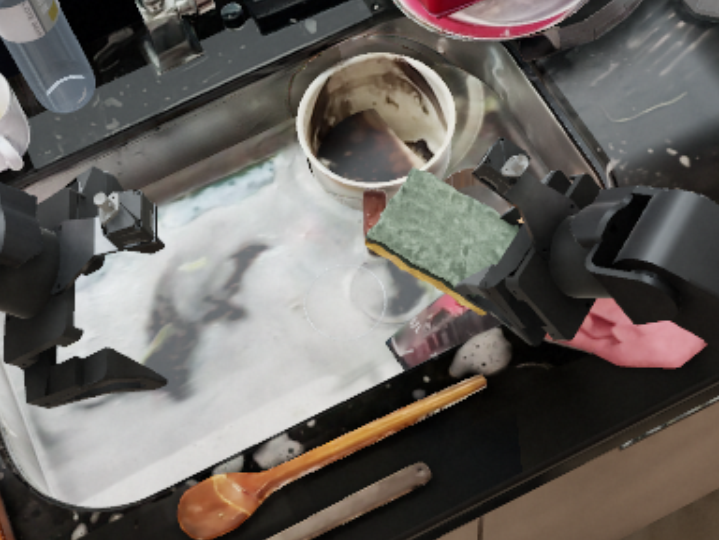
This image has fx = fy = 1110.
How far from the spot at pixel x=302, y=389 is the tap at x=163, y=12?
(A) 374 millimeters
(B) 165 millimeters
(C) 248 millimeters
A
is the clear bottle at x=44, y=30 further away than 400 millimeters from cam
(A) Yes
(B) No
A
Where along the depth axis is the spot at pixel x=263, y=300, counting from the camera?
(A) 520 millimeters
(B) 1079 millimeters
B
How far away from the viewer does the tap at x=163, y=12 sit?
(A) 1027 millimeters
(B) 572 millimeters
(C) 319 millimeters
A
Depth estimate for the spot at pixel x=246, y=244, please.
(A) 2185 millimeters
(B) 1107 millimeters
(C) 3070 millimeters
(D) 1556 millimeters
B
The clear bottle at x=44, y=30 and the spot at pixel x=276, y=30: distance?
(A) 237 millimeters
(B) 136 millimeters
A
Q: distance between the spot at pixel x=176, y=359 and the spot at pixel x=244, y=182?
(A) 329 millimeters
(B) 200 millimeters
B
